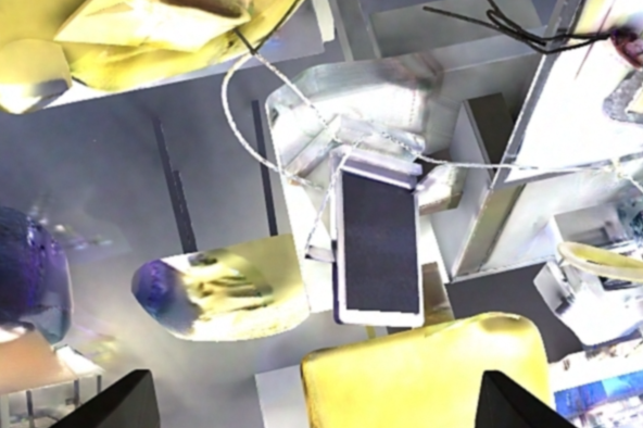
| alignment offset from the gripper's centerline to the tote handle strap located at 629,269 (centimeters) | right by 21.2, then down by 15.0 |
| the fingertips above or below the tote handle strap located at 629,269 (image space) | below |
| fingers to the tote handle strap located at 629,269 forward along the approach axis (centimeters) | 29.8 |
